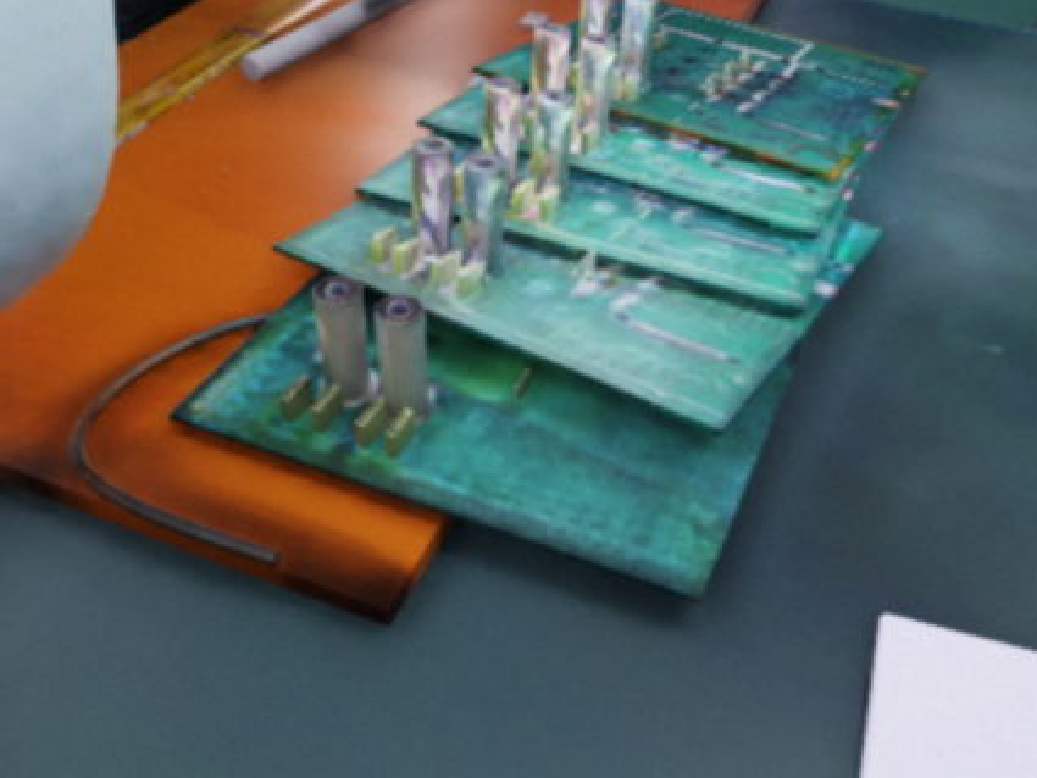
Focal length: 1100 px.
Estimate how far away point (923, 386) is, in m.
0.29
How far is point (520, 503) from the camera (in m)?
0.24
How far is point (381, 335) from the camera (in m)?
0.24
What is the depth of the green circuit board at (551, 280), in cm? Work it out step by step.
True size: about 13.5 cm
Opposite edges: (300, 230), (807, 331)
Size in the image = sqrt((807 - 300)^2 + (331 - 230)^2) = 517 px
Distance from the camera = focal length * true size / size in the image = 1100 * 13.5 / 517 = 28.7 cm
